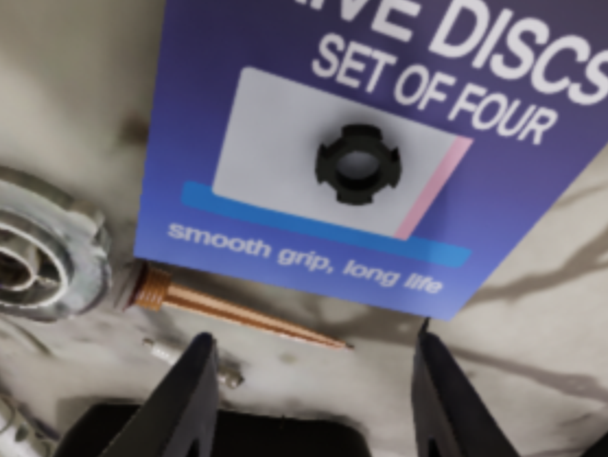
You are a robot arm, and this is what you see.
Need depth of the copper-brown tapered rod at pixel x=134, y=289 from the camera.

19.1 centimetres.

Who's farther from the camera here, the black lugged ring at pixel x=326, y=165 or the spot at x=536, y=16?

It would be the black lugged ring at pixel x=326, y=165.

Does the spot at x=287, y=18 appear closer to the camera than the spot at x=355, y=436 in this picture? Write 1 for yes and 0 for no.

1

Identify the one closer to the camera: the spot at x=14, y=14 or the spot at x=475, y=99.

The spot at x=475, y=99, by the look of it.

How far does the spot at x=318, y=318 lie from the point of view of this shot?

I'd say 23.4 centimetres.

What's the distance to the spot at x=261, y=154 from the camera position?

Roughly 13.5 centimetres from the viewpoint.

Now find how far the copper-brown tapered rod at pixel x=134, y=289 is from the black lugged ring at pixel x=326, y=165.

Looks like 10.7 centimetres.

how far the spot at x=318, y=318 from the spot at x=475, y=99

14.5 centimetres

